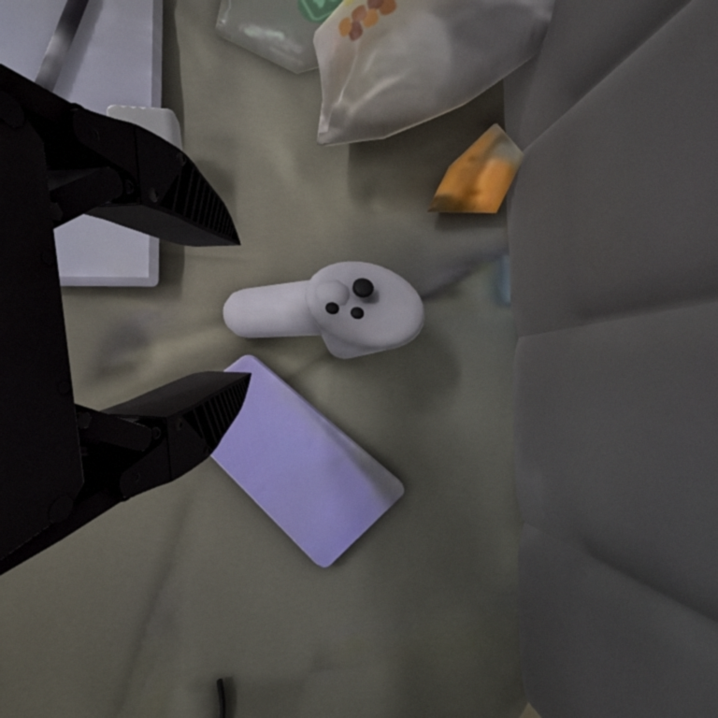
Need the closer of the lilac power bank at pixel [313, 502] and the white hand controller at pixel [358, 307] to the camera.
The white hand controller.
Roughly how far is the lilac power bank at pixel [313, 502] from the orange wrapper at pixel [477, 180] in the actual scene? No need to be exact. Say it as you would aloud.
Twenty-eight centimetres.
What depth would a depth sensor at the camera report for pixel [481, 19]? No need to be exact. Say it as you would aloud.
Twenty-six centimetres.
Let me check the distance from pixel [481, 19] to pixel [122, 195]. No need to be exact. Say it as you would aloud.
Twenty-eight centimetres.
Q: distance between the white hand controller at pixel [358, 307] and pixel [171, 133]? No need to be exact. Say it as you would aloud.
Sixteen centimetres.
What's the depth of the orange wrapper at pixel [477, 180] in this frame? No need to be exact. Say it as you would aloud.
Thirty centimetres.
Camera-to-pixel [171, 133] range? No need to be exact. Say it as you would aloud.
Twenty-three centimetres.
